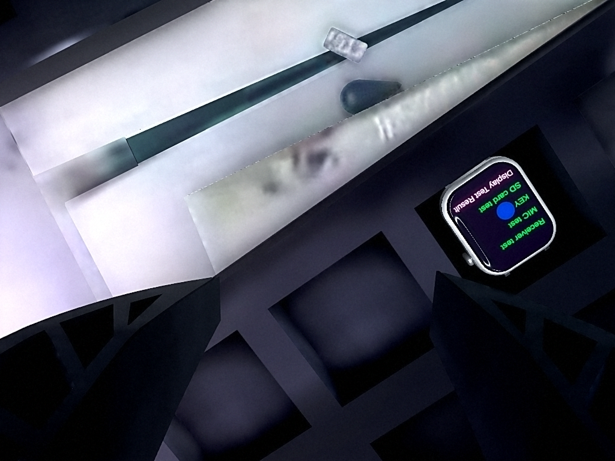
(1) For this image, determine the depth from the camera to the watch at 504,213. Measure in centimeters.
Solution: 23.6 centimeters
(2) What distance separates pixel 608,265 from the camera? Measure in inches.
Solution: 9.0 inches
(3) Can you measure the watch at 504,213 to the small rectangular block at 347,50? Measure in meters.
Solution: 0.097 meters
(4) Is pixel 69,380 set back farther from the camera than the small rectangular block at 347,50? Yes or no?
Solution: No
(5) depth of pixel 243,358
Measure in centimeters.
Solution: 26.2 centimeters
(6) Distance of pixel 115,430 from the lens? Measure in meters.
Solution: 0.079 meters
